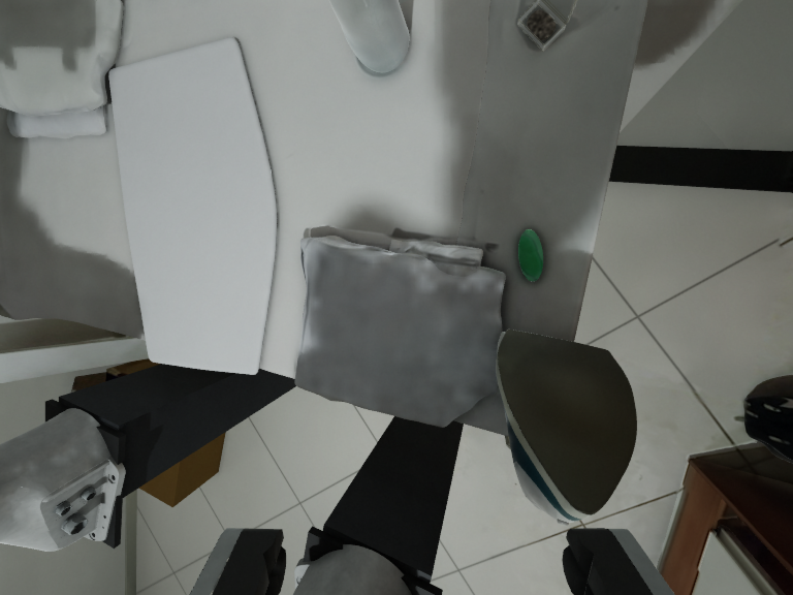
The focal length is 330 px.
Relative to the gripper, how far over to the left or right is the spot at column 341, row 289? Answer in centimetres. Tell me briefly.
Answer:
8.2cm to the left, more or less.
In the approach direction, what's the distance between the fingertips and the green oval lid? Answer in centimetres. Tell me briefly.
Answer:
Close to 31.5cm.
is the gripper right of the spot at column 432, row 352
Answer:
No.
How far forward of the tool tip is the spot at column 432, row 352, along the tool axis? Answer in centimetres. Tell me briefly.
Answer:
Still 30.2cm.
how much do i slide the jaws over and up or down so they're lined up on the green oval lid
Answer in centimetres. Answer in a sentence.
Answer:
The offset is 15.0cm to the right and 3.1cm up.
Would you say the spot at column 326, row 348 is less than 25cm from the gripper's fingertips?
Answer:
No.
Along the approach vector, what's the offset from the TCP to the spot at column 341, row 289? Answer in centimetres. Tell me briefly.
Answer:
35.3cm along the approach axis.
